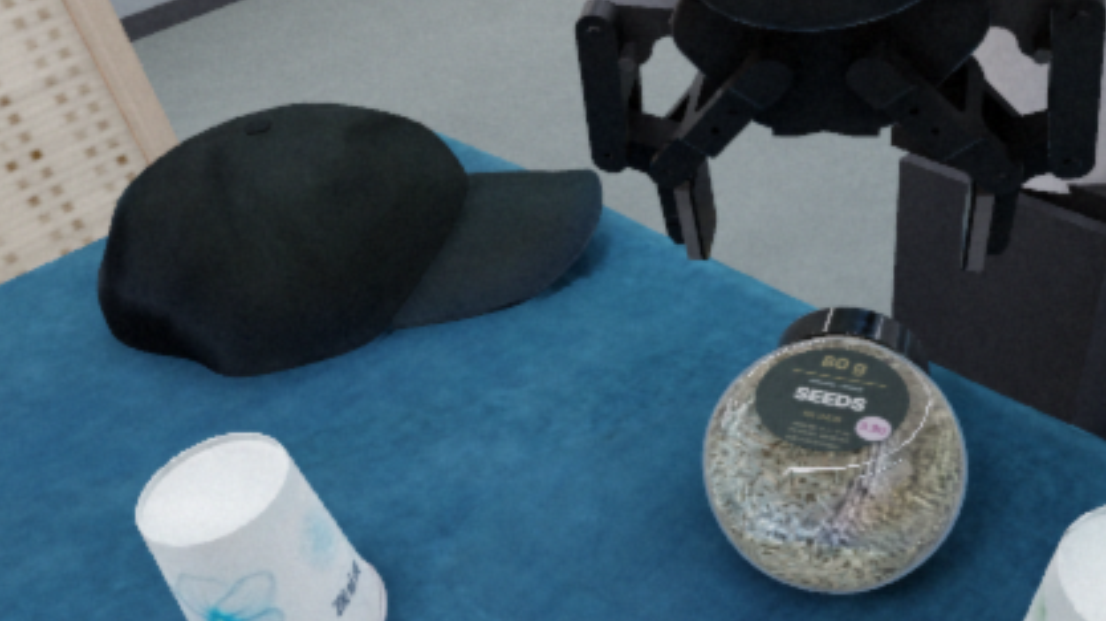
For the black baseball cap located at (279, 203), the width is 14.1 centimeters.
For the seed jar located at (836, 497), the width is 9.3 centimeters.
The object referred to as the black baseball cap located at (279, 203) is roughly 24.9 centimeters long.
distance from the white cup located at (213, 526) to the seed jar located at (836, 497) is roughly 20.8 centimeters
